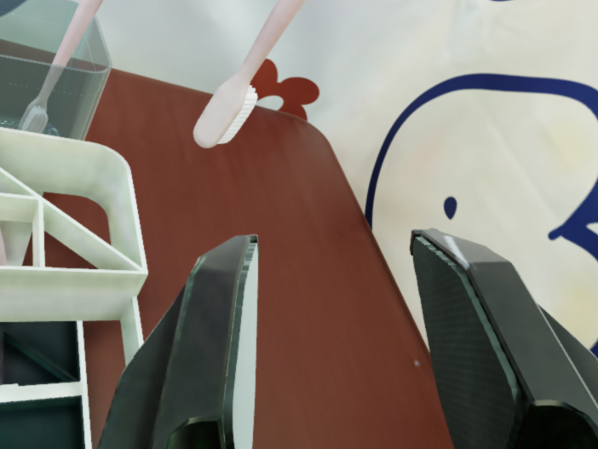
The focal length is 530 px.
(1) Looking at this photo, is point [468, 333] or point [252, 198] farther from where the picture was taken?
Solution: point [252, 198]
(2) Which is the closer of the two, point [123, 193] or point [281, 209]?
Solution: point [123, 193]
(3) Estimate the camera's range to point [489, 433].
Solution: 6.7 centimeters
